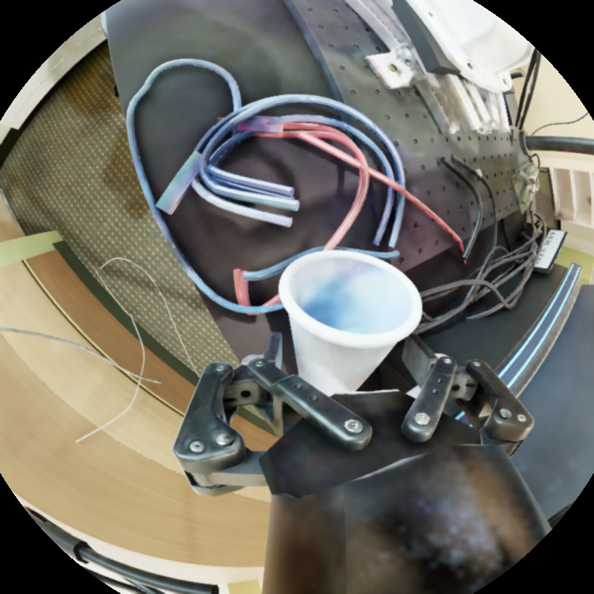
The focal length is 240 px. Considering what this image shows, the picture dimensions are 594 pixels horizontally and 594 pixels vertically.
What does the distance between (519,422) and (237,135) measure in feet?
0.700

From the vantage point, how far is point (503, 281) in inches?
8.24

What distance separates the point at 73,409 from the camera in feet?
1.064

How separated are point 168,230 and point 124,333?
2.544ft

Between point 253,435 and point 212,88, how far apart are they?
1.151m

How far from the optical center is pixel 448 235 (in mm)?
210

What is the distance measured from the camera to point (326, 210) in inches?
7.04

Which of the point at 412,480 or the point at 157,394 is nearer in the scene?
the point at 412,480

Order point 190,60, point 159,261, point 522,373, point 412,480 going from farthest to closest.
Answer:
point 159,261
point 522,373
point 190,60
point 412,480

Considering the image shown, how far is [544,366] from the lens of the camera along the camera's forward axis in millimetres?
148

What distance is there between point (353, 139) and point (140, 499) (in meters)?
0.707

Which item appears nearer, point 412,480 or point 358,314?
point 412,480

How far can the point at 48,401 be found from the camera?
10.62 inches

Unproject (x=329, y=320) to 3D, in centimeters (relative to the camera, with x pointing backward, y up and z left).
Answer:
(-19.7, -2.0, -2.7)

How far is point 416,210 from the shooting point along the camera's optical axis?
0.188m

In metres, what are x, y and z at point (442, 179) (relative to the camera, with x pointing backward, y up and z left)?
(-0.186, 0.116, -0.144)

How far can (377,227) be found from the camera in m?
0.192
